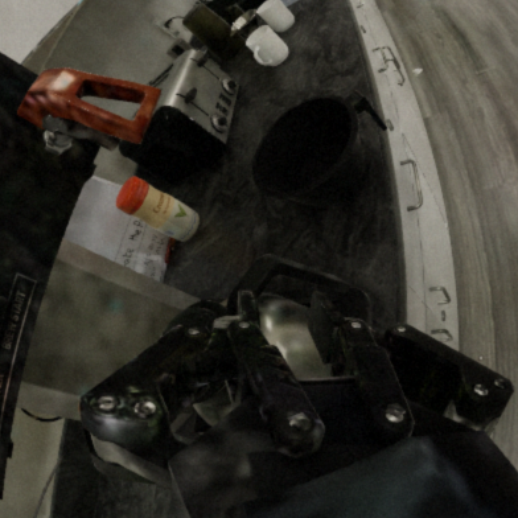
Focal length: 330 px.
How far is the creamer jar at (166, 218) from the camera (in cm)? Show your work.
True size ≈ 7.5 cm
Edge pixels: (159, 231), (178, 199)
Apparent size = √((178 - 159)² + (231 - 199)²) = 37 px
Distance = focal length · true size / apparent size = 330 · 7.5 / 37 = 66.9 cm
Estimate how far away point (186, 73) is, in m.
0.710
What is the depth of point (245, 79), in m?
0.862
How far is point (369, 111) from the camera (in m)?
0.405
